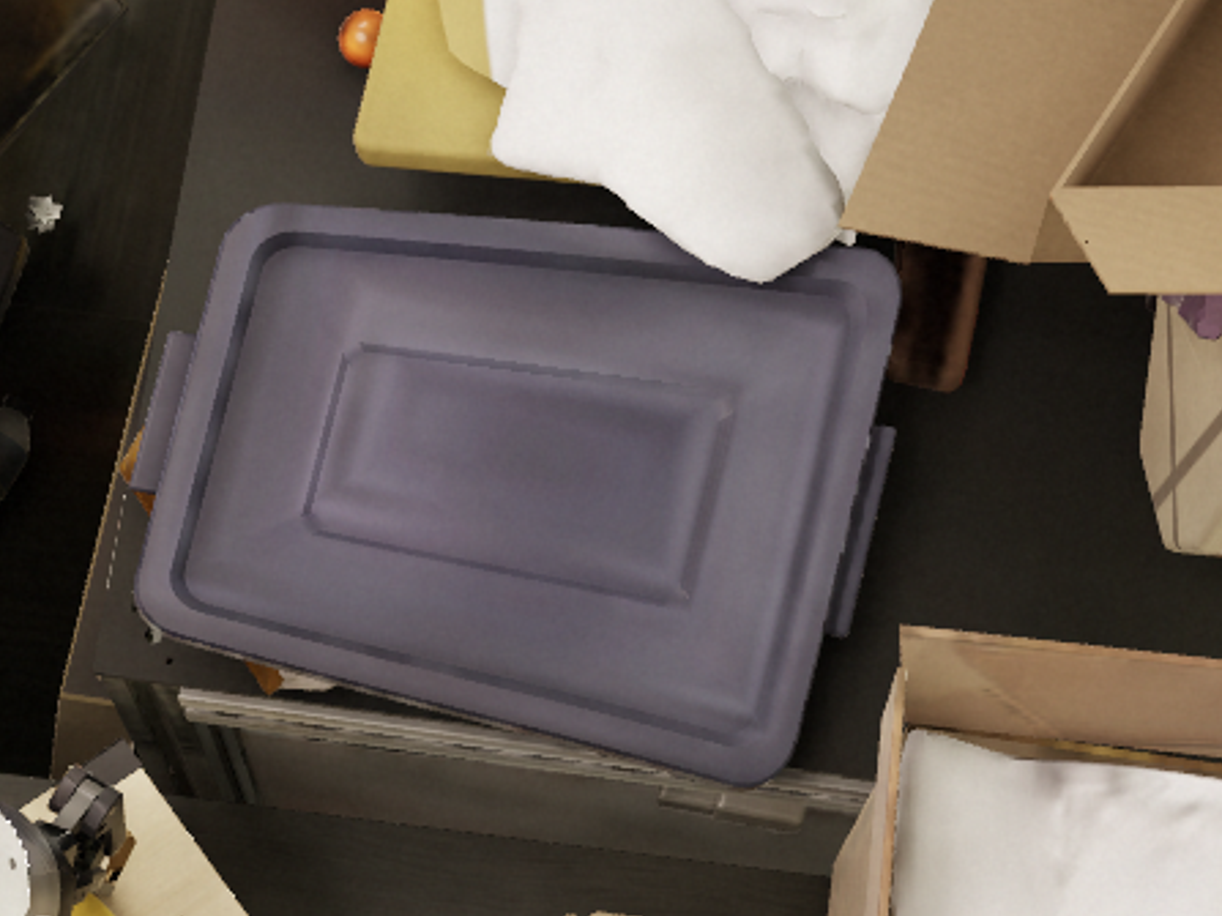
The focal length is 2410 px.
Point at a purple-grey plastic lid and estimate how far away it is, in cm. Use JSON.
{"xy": [556, 395], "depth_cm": 128.4}
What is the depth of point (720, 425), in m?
1.29
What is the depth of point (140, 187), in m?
2.28
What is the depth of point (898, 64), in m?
1.29
